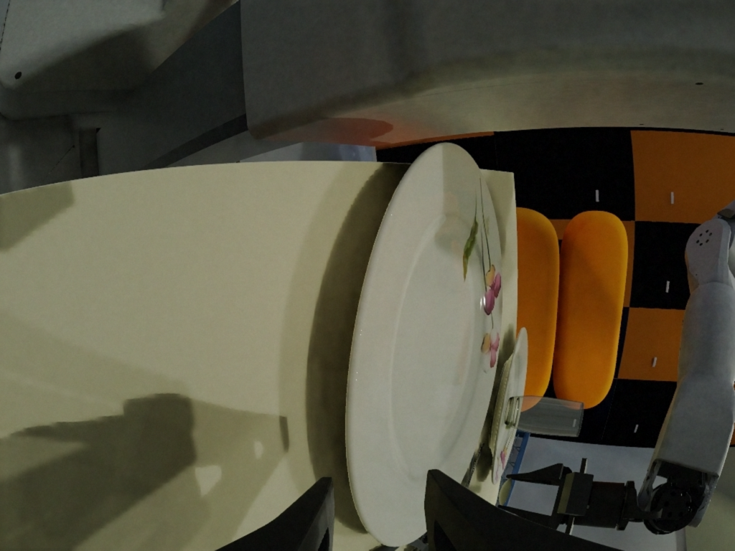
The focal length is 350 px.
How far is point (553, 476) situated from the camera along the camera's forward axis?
1.048 feet

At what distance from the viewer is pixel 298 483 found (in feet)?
0.414

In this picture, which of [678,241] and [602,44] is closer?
[602,44]

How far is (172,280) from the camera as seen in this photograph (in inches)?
3.28

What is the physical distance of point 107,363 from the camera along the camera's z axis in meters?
0.067

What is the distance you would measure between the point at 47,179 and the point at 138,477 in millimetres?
549

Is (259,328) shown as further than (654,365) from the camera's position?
No

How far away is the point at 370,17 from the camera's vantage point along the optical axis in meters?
0.140

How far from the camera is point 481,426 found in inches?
12.13

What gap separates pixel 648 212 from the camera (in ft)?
3.376

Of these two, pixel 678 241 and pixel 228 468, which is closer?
pixel 228 468

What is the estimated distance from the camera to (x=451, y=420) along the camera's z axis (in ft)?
0.866

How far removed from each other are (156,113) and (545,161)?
133.0 cm

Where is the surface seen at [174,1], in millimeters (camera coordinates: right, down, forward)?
(-228, -323, 279)

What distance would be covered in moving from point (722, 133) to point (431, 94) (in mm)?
1531

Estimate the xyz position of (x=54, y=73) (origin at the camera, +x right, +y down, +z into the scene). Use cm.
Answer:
(-38.7, -25.0, 25.6)

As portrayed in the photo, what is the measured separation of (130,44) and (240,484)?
48.7cm
